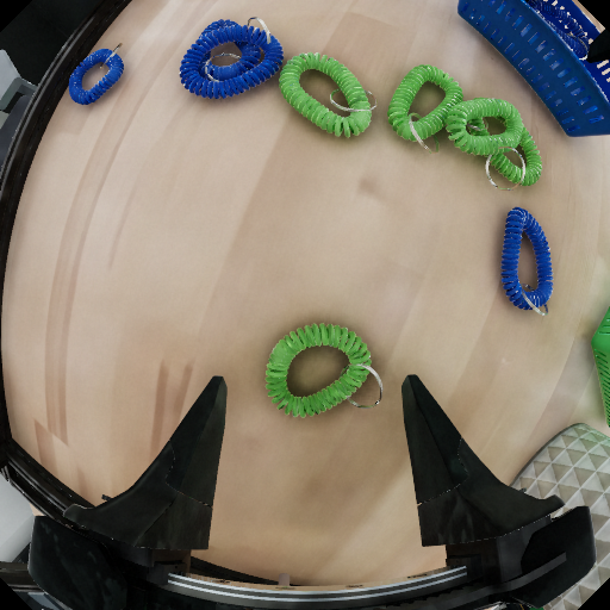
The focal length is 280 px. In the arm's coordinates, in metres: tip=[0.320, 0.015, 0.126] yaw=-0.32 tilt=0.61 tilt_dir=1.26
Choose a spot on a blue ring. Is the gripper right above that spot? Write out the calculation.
Blue ring: at (543, 271)
Spot straight below the gripper: (314, 363)
Gap right in the picture ≈ 0.135 m
Gap up in the picture ≈ 0.051 m
Picture right, in the arm's axes = (cos(yaw), sin(yaw)) = (cos(-0.32), sin(-0.32)) = (0.949, -0.315)
Picture up, in the arm's axes = (-sin(yaw), cos(yaw)) = (0.315, 0.949)
Move = gap right × picture right + gap up × picture up = 0.135 × (0.949, -0.315) + 0.051 × (0.315, 0.949) = (0.144, 0.006) m
New position = tip + move = (0.320, 0.015) + (0.144, 0.006) = (0.464, 0.021) m
Length of the move = √(0.144² + 0.006²) = 0.144 m
Lined up (within 0.02 m)? 0.144 ≥ 0.02, so no
